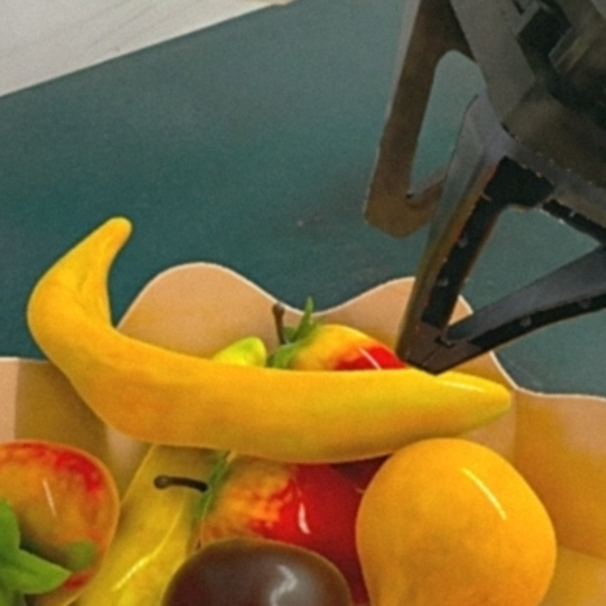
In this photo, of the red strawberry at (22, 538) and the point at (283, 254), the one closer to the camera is the red strawberry at (22, 538).
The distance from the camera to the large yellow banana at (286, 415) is 13.3 inches.
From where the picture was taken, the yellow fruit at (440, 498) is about 12.2 inches away.
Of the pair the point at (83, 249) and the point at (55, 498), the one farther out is the point at (83, 249).
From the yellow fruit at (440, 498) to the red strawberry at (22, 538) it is 4.7 inches.
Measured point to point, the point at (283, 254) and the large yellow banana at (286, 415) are 8.3 inches apart.
